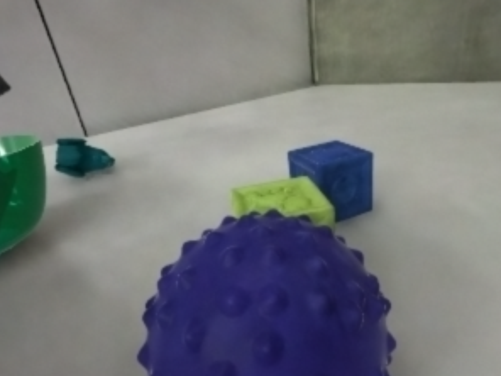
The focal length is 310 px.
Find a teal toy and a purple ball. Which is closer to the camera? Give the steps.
Teal toy: pixel (82, 156), depth ≈ 43.1 cm
Purple ball: pixel (258, 320), depth ≈ 7.6 cm
Depths: 7.6 < 43.1
Answer: purple ball
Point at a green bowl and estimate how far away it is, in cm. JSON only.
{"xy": [5, 182], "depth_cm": 23.5}
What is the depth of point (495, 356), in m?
0.140
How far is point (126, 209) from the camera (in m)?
0.329
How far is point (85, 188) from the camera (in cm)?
40.0
